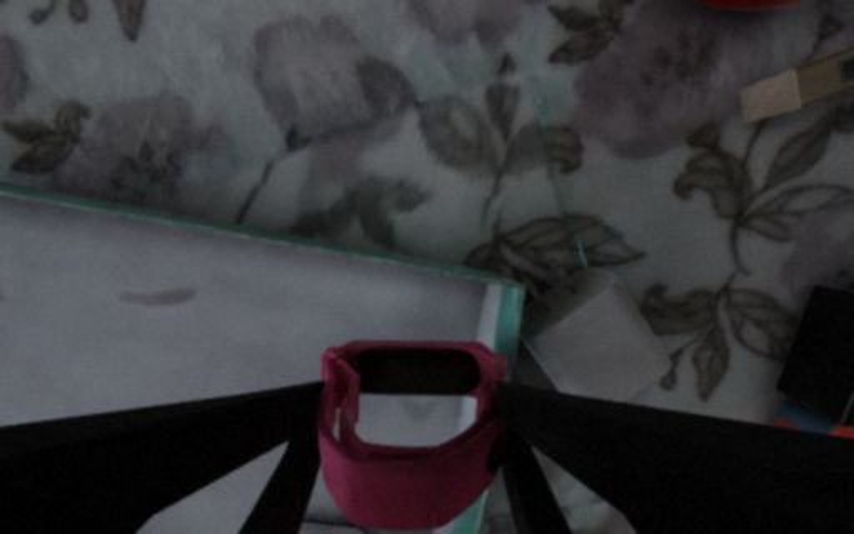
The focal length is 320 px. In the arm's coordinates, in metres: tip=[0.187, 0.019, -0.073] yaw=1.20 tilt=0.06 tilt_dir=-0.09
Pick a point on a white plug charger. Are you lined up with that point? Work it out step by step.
White plug charger: pixel (587, 307)
Going straight down, the gripper lands at: (413, 380)
Offset right in the image ≈ 0.063 m
Offset up in the image ≈ 0.020 m
Image right, in the arm's axes = (cos(yaw), sin(yaw)) = (cos(1.20), sin(1.20)) = (0.362, 0.932)
Image up, in the arm's axes = (-sin(yaw), cos(yaw)) = (-0.932, 0.362)
Move = offset right × image right + offset up × image up = 0.063 × (0.362, 0.932) + 0.020 × (-0.932, 0.362) = (0.004, 0.066) m
New position = tip + move = (0.187, 0.019) + (0.004, 0.066) = (0.191, 0.085) m
Distance to move = √(0.004² + 0.066²) = 0.066 m
Lined up (within 0.02 m)? 0.066 ≥ 0.02, so no
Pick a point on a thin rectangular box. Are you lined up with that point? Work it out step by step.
Thin rectangular box: pixel (789, 97)
Going straight down, the gripper lands at: (413, 380)
Offset right in the image ≈ 0.135 m
Offset up in the image ≈ 0.094 m
Image right, in the arm's axes = (cos(yaw), sin(yaw)) = (cos(1.20), sin(1.20)) = (0.362, 0.932)
Image up, in the arm's axes = (-sin(yaw), cos(yaw)) = (-0.932, 0.362)
Move = offset right × image right + offset up × image up = 0.135 × (0.362, 0.932) + 0.094 × (-0.932, 0.362) = (-0.039, 0.160) m
New position = tip + move = (0.187, 0.019) + (-0.039, 0.160) = (0.148, 0.179) m
Distance to move = √((-0.039)² + 0.160²) = 0.165 m
Lined up (within 0.02 m)? 0.165 ≥ 0.02, so no
